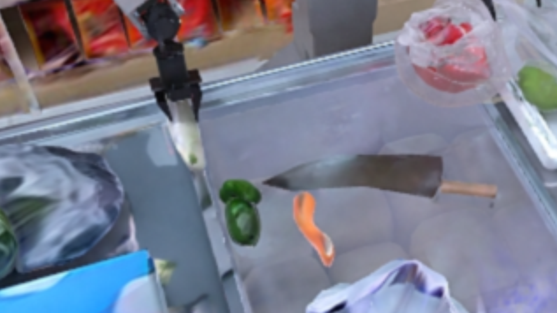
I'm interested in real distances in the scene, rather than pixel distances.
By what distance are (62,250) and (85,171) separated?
193mm

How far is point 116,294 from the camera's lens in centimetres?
136.3

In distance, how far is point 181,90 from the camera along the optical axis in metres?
1.541

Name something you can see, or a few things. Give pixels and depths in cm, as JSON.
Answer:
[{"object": "clear plastic bag", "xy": [550, 48], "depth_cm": 164.6}]

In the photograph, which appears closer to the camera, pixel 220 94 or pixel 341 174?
pixel 341 174

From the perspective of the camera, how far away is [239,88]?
1.880 metres

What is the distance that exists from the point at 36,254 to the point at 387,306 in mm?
702

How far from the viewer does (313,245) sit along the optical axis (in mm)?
1551

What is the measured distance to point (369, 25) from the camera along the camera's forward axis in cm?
208.9

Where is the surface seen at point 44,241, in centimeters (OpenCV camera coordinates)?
(-45.4, 16.7, 154.2)

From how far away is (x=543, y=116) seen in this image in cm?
176.3

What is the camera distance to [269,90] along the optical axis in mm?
1870

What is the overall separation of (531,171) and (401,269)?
1.783ft

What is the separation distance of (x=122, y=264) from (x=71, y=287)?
95 mm

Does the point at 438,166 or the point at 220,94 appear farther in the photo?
the point at 220,94

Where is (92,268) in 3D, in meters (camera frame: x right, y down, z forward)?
(-0.331, 0.199, 1.402)

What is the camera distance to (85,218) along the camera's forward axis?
157.5 cm
